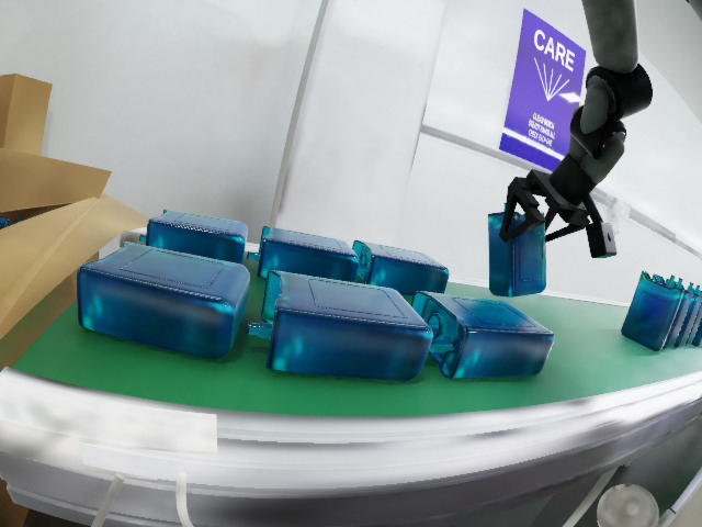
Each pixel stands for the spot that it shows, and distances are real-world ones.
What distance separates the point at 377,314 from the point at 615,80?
33.2 cm

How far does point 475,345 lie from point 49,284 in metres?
0.367

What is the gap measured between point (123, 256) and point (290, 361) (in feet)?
0.507

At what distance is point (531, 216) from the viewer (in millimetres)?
406

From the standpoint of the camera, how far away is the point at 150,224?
0.375 metres

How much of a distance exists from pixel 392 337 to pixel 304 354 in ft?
0.203

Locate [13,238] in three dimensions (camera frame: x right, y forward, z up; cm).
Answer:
(-40.7, 30.7, 3.0)

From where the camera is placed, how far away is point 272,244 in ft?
1.360

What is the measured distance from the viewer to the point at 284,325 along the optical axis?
0.763 feet

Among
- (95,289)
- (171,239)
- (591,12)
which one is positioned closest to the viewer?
(95,289)

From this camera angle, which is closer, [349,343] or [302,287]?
[349,343]

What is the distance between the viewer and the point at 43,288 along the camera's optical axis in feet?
0.765

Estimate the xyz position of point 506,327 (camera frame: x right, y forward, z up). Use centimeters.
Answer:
(13.5, 29.5, -5.6)

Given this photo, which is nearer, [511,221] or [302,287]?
[302,287]

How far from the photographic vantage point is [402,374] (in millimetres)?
263

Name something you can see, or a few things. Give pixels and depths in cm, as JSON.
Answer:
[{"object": "blue plastic container", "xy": [307, 326], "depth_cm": 23.6}]

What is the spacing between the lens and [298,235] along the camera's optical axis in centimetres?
47.5

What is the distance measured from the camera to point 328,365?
0.248m
